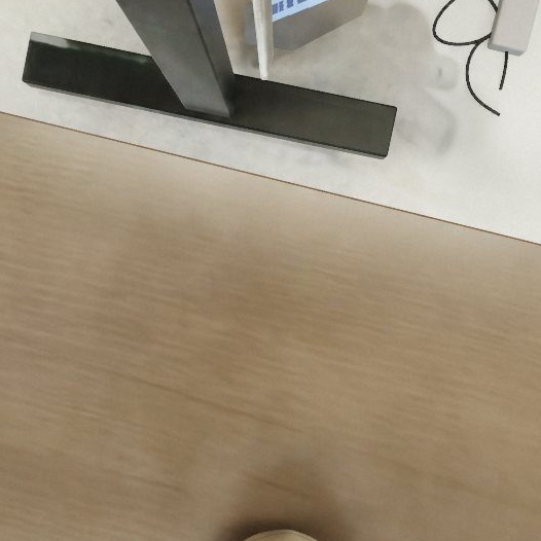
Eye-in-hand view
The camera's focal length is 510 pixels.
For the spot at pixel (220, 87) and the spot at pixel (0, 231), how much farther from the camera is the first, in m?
~0.486m
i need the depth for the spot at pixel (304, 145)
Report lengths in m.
~0.867m
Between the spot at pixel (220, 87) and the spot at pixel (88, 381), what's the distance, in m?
~0.556m
